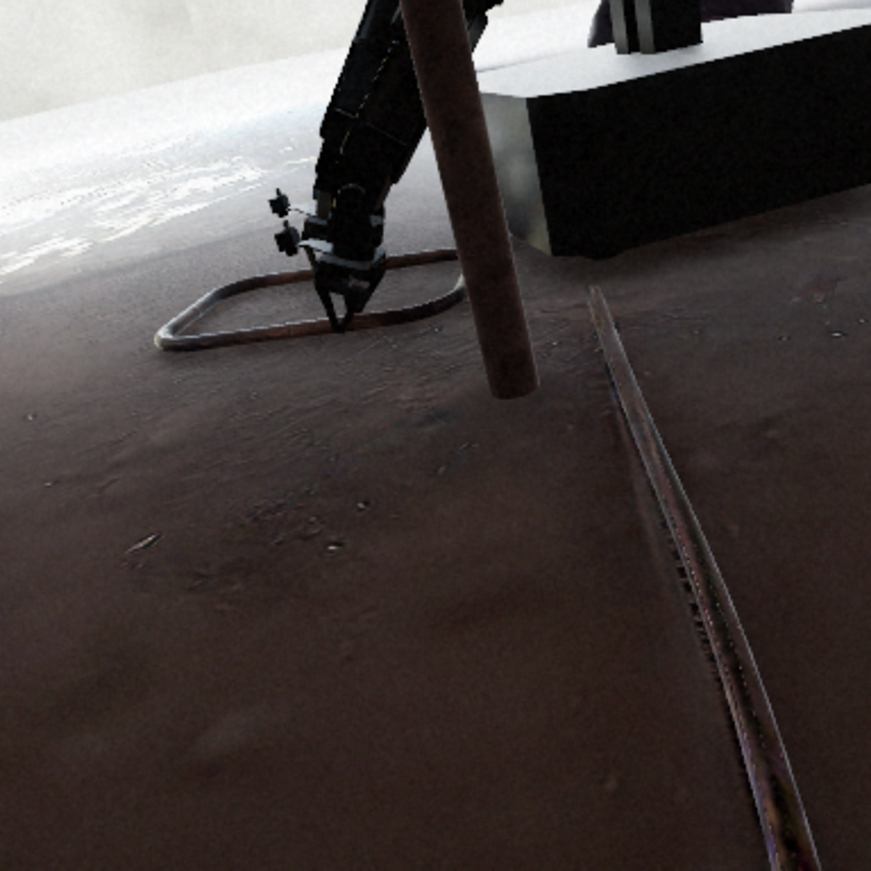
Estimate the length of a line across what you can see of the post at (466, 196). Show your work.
Physical size ≈ 5.3 cm
Opposite edges: (447, 201), (501, 190)
Apparent size = sqrt((501 - 447)^2 + (201 - 190)^2) = 55 px
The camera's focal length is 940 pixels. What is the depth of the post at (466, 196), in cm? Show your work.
Depth = focal length * physical size / apparent size = 940 * 5.3 / 55 = 90.6 cm
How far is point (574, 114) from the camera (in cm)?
116.7
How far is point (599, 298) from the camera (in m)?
1.17
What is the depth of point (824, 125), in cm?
125.9
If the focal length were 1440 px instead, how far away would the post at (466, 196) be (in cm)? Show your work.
Depth = focal length * physical size / apparent size = 1440 * 5.3 / 55 = 138.8 cm
